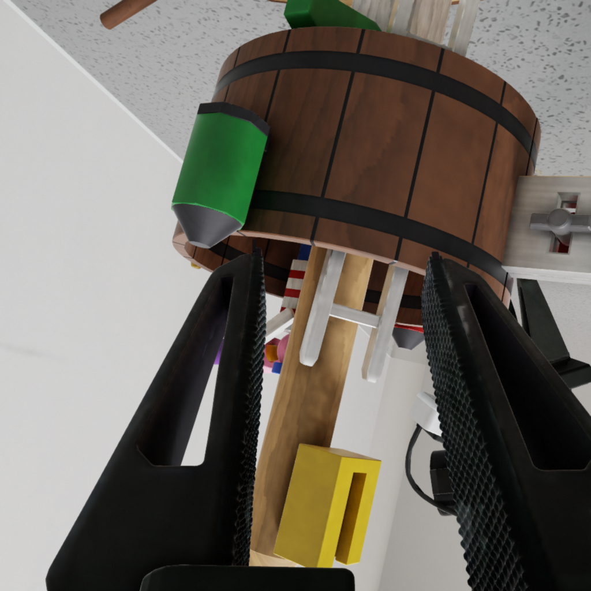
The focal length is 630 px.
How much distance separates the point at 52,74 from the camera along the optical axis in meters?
0.453

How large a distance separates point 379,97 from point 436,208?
3.0 centimetres

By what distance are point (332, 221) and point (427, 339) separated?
43mm

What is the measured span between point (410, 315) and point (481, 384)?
0.478ft

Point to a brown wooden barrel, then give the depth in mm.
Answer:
[399,151], 150 mm

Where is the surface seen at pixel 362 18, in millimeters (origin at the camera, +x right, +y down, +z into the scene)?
(20, -82, 184)

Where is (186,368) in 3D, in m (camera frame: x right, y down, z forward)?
(-0.017, 0.011, 0.098)

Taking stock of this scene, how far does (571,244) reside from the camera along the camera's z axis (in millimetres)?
158

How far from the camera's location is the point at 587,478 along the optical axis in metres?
0.073

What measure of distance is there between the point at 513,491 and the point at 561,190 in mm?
112

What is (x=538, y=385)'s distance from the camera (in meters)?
0.092

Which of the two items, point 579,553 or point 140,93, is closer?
point 579,553

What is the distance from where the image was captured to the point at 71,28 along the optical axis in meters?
0.422

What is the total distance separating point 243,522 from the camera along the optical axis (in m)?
0.079

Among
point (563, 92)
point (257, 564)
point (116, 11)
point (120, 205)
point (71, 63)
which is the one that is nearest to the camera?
point (257, 564)

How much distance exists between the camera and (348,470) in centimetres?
17.0

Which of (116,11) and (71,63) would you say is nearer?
(116,11)

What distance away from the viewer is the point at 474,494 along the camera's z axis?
0.084m

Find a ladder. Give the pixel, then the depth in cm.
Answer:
(331, 267), 16.4 cm
